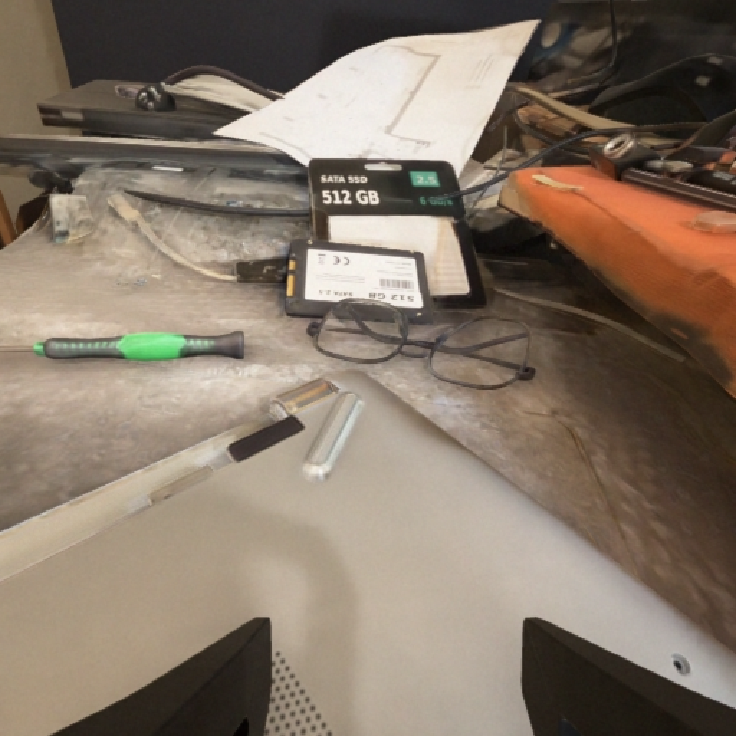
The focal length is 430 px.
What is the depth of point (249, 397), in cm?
21.1
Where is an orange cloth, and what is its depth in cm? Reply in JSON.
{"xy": [696, 291], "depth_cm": 16.8}
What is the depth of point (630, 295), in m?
0.20
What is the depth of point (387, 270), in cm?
31.0
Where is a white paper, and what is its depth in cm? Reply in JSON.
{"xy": [423, 109], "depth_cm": 43.9}
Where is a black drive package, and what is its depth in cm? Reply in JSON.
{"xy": [387, 216], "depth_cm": 34.1}
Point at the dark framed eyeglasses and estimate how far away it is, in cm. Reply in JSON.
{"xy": [380, 338], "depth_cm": 25.2}
